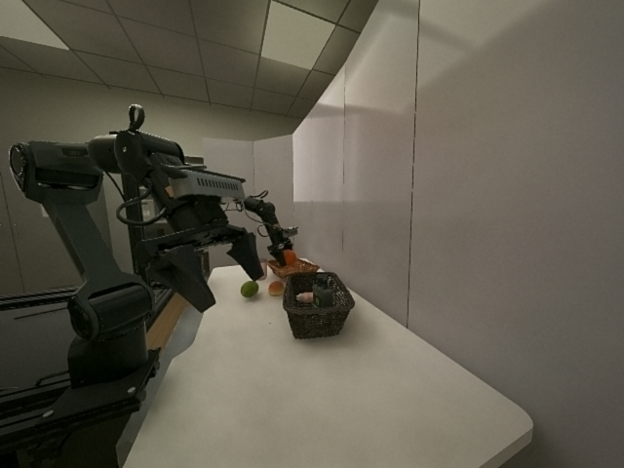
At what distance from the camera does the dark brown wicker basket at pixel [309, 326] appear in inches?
19.8
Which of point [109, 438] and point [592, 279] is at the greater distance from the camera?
point [109, 438]
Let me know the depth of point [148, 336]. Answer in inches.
68.8
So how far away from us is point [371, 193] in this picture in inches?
27.0
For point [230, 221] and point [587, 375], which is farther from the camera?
point [230, 221]
